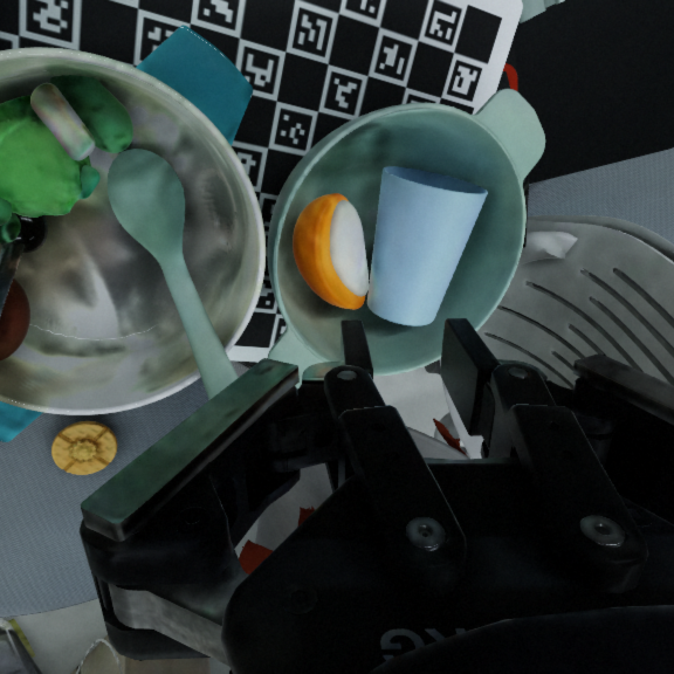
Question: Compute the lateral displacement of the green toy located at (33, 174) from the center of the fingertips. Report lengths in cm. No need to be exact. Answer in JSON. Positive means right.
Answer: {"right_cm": -13}

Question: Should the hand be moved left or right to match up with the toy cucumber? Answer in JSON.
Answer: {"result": "left"}

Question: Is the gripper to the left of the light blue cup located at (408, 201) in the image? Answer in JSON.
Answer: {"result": true}

